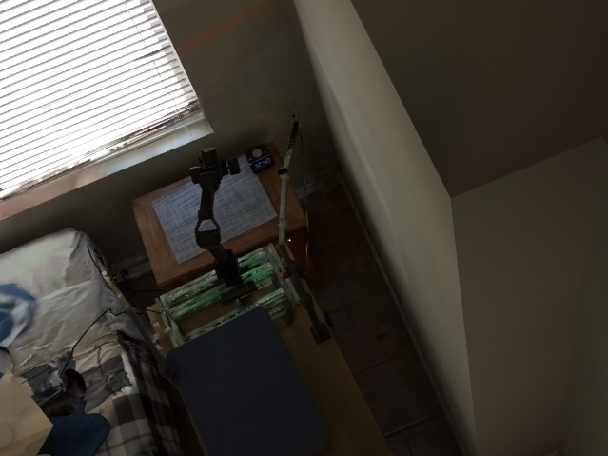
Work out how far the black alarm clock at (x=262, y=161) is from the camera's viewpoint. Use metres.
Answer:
4.36 m.
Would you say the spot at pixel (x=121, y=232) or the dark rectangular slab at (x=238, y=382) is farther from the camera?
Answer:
The spot at pixel (x=121, y=232).
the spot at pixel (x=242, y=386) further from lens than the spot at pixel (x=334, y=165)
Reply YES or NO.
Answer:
NO.
